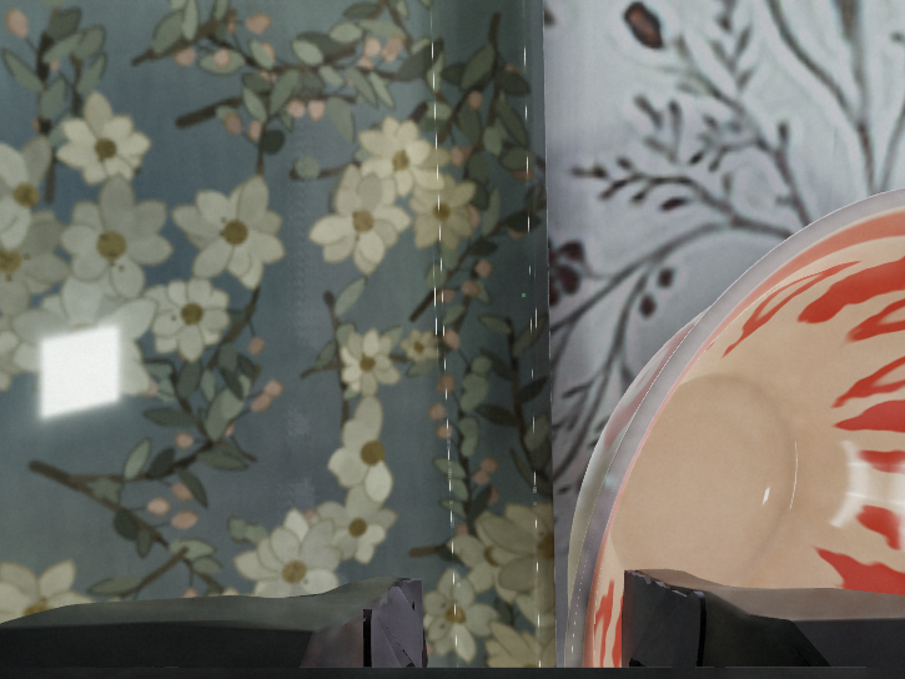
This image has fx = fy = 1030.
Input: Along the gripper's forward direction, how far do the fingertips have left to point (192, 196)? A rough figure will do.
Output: Approximately 3 centimeters.
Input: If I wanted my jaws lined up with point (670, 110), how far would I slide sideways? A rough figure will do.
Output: It's 3 centimeters right.
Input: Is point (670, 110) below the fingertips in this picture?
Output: No.
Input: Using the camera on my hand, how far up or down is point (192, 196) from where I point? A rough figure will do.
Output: I'd say 6 centimeters up.
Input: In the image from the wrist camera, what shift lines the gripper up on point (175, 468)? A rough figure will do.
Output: 5 centimeters left and 1 centimeter up, roughly.
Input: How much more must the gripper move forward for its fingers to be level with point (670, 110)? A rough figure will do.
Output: Roughly 7 centimeters ahead of the tips.
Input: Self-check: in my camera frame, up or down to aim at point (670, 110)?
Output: The answer is up.
